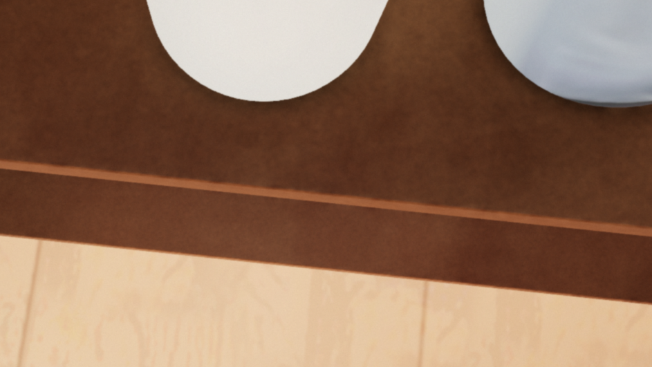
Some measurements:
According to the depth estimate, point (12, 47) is 12.9 in from the camera.
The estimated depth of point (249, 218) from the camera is 27.9 in.
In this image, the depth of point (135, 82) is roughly 12.9 in.
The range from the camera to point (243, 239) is 27.8 in.
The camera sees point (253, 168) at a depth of 12.6 in.
